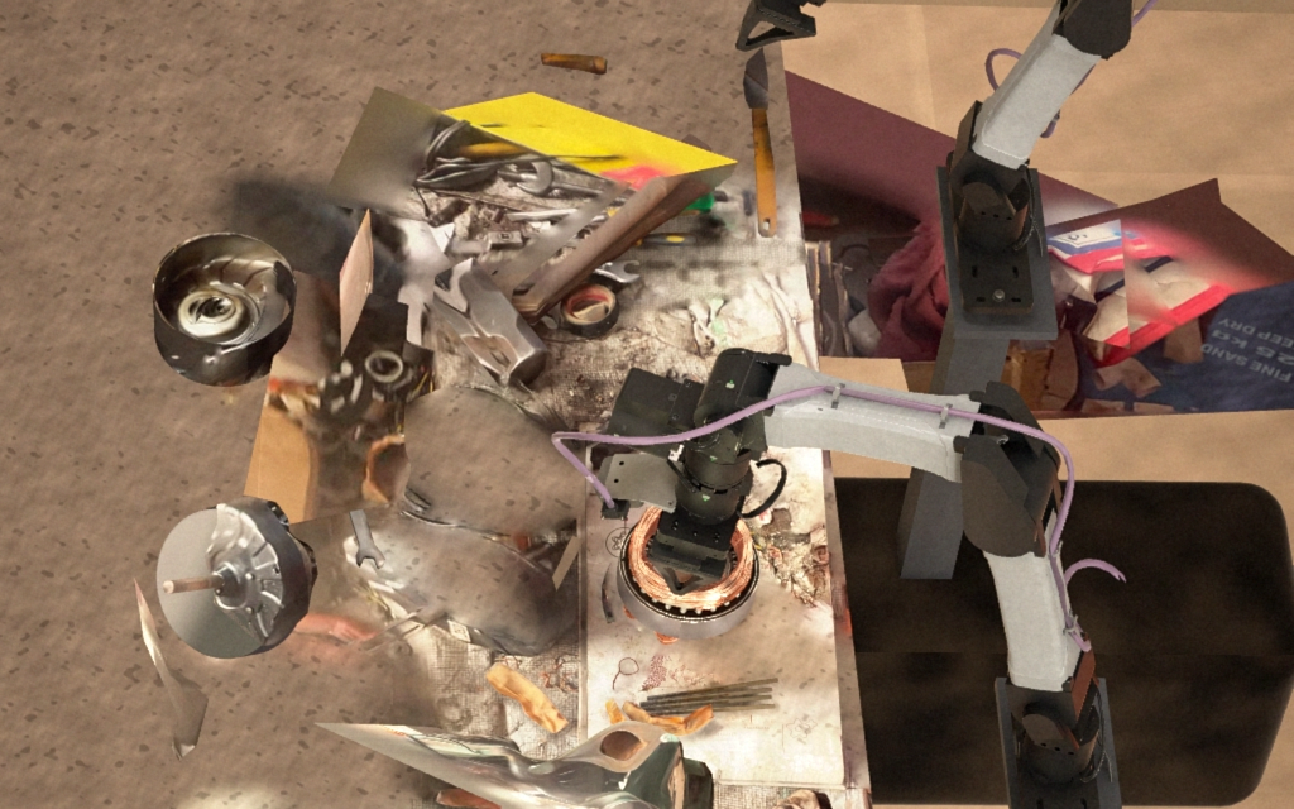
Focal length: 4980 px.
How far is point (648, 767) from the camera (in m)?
4.328
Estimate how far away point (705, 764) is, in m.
4.400
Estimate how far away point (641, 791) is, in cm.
432.4
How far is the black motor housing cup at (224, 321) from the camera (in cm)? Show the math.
Physical size ≈ 15.3 cm
Edges: (224, 232), (224, 386)
Size in pixels = 386 − 232 = 154 px
Distance from the camera = focal length × physical size / size in pixels = 4980 × 15.3 / 154 = 494.8 cm
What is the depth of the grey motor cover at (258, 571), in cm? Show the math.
Physical size ≈ 15.2 cm
Edges: (161, 607), (313, 552)
Size in pixels = √((313 − 161)² + (607 − 552)²) = 162 px
Distance from the camera = focal length × physical size / size in pixels = 4980 × 15.2 / 162 = 467.3 cm
